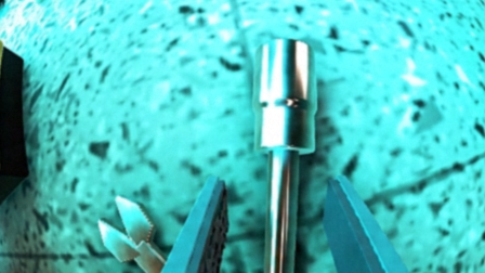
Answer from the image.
| the spot at <83, 173> along-axis offset from the jaw tips | 25 mm |
| the spot at <68, 168> along-axis offset from the jaw tips | 26 mm |
| the socket @ <276, 61> along-axis offset from the jaw tips | 20 mm |
| the spot at <68, 168> lateral offset from the fingertips | left 118 mm |
| L/R of the spot at <83, 173> w.r.t. gripper | left |
